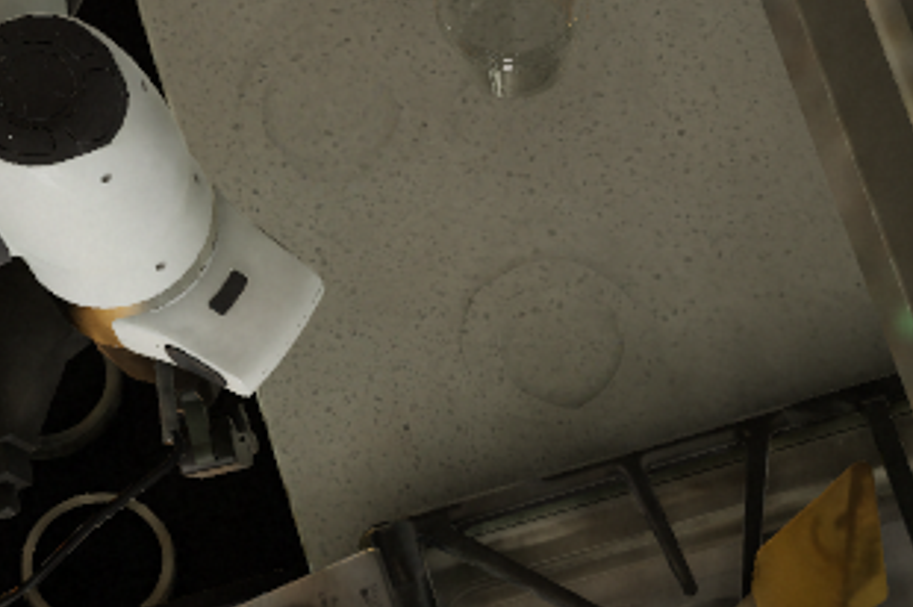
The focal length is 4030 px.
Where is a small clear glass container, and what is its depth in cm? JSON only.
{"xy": [540, 16], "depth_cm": 221.9}
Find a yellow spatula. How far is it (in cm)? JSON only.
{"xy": [796, 590], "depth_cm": 204.1}
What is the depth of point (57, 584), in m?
2.293
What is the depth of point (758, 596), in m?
2.040
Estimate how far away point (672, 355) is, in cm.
215.0
